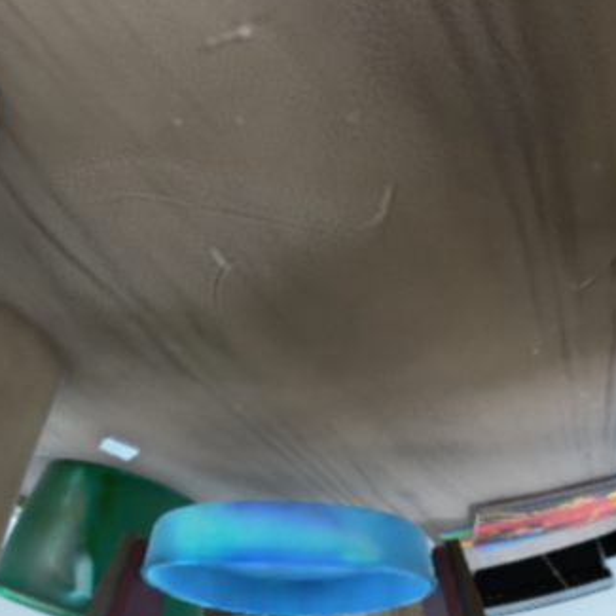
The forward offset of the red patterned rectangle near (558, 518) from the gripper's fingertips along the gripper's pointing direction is 0.14 m.
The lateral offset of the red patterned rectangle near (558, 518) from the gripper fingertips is 0.18 m to the right.
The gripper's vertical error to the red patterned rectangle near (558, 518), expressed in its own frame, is 0.16 m down.
